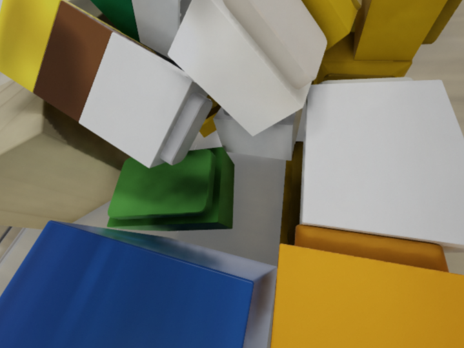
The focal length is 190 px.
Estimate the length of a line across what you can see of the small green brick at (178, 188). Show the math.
Real span ≈ 5.0 cm
Endpoints: (114, 191), (233, 187)
Span in pixels = √((233 − 114)² + (191 − 187)²) = 119 px
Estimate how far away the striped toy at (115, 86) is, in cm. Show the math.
Real span ≈ 7.4 cm
Endpoints: (0, 12), (195, 138)
Span in pixels = √((195 − 0)² + (138 − 12)²) = 232 px
Distance = focal length × real span ÷ span in pixels = 190 × 7.4 ÷ 232 = 6.1 cm
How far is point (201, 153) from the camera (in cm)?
7.9
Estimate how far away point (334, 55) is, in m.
0.079
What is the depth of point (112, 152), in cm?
9.6
